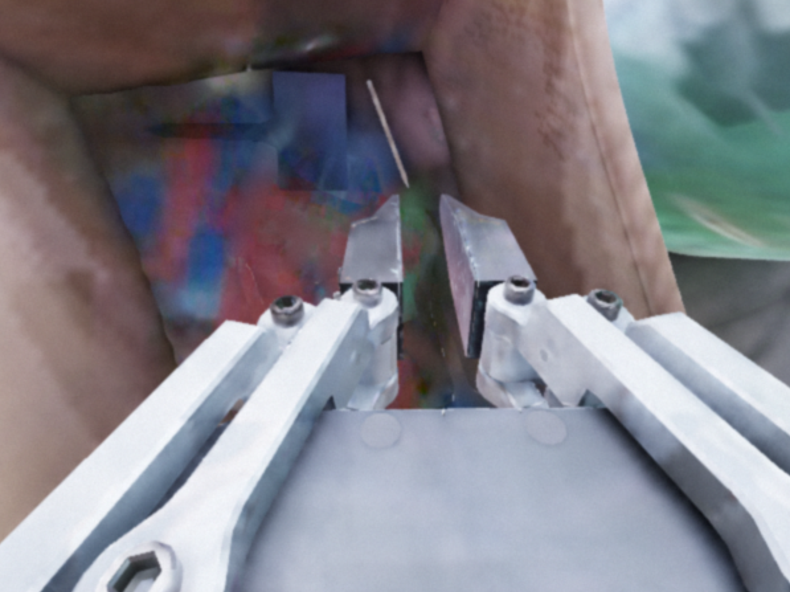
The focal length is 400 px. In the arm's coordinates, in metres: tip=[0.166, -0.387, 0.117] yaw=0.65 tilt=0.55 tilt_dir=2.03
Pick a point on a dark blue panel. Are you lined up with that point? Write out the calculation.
Dark blue panel: pixel (310, 103)
Going straight down, the gripper lands at: (388, 225)
Offset right in the picture ~ -0.042 m
Offset up in the picture ~ 0.065 m
Picture right, in the arm's axes = (cos(yaw), sin(yaw)) = (cos(0.65), sin(0.65)) = (0.796, 0.605)
Picture up, in the arm's axes = (-sin(yaw), cos(yaw)) = (-0.605, 0.796)
Move = offset right * picture right + offset up * picture up = -0.042 * (0.796, 0.605) + 0.065 * (-0.605, 0.796) = (-0.073, 0.026) m
New position = tip + move = (0.166, -0.387) + (-0.073, 0.026) = (0.093, -0.361) m
Length of the move = sqrt((-0.073)**2 + 0.026**2) = 0.077 m
Lined up (within 0.02 m)? 0.077 >= 0.02, so no
